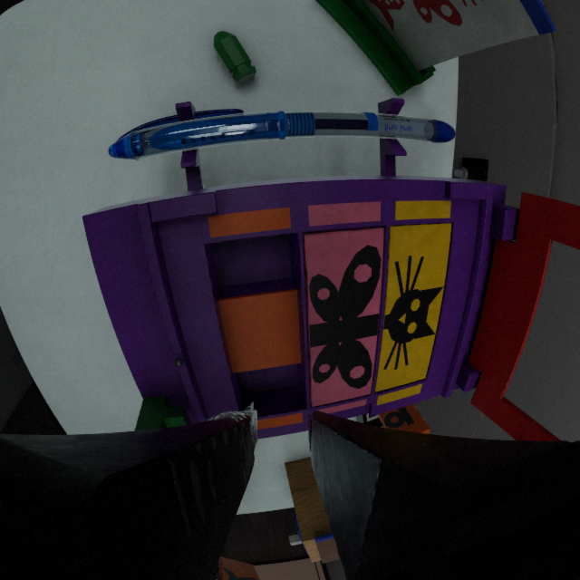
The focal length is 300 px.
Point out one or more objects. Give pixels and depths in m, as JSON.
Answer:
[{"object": "pen", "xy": [437, 133], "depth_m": 0.109}, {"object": "blue cylinder", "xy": [242, 129], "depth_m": 0.098}, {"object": "easel", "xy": [366, 24], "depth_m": 0.161}, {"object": "crayon", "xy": [236, 61], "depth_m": 0.157}, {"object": "craft station", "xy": [214, 344], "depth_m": 0.124}]

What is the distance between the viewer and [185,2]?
5.50 inches

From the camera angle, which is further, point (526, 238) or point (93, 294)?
point (93, 294)

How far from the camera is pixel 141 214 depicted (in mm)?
94

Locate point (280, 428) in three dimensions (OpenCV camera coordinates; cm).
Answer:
(-0.5, 7.6, 15.3)

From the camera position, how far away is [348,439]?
0.052 meters

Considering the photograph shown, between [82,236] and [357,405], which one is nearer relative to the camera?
[357,405]

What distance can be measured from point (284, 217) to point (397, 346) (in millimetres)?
88

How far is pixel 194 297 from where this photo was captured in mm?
114

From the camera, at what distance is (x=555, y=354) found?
390mm

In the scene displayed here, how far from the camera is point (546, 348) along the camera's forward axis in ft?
1.354

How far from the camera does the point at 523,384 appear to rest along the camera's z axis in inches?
18.38

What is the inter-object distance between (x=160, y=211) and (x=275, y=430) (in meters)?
0.126

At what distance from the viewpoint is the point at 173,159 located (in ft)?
0.631

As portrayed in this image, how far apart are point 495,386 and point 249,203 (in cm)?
16.3

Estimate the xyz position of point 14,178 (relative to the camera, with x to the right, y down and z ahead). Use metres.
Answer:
(-0.234, -0.094, 0.164)

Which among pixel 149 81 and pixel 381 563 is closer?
pixel 381 563

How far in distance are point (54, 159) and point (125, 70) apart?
89 mm
